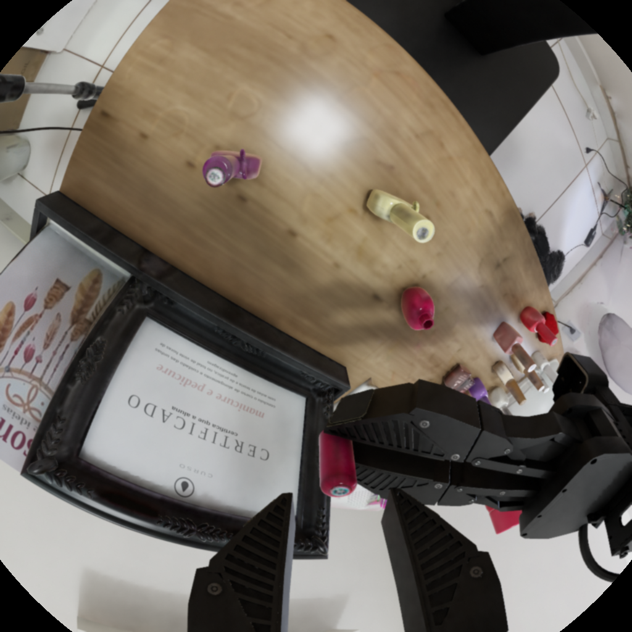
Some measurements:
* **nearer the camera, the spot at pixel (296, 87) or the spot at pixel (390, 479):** the spot at pixel (390, 479)
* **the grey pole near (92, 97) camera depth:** 35.2 centimeters
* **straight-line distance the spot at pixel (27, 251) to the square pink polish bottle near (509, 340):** 55.7 centimeters
